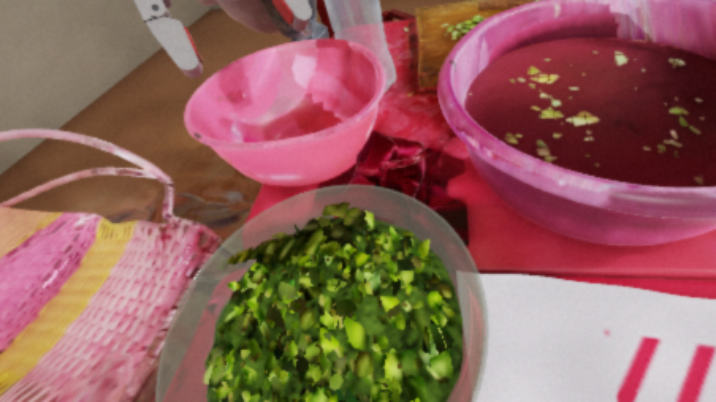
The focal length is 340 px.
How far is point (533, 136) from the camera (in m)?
0.35
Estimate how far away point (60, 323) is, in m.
0.72
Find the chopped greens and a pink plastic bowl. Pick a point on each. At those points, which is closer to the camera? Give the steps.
Chopped greens: pixel (322, 347), depth ≈ 25.5 cm
Pink plastic bowl: pixel (273, 94), depth ≈ 51.3 cm
Comparison: 25.5 < 51.3
Closer: chopped greens
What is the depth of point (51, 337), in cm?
69.9
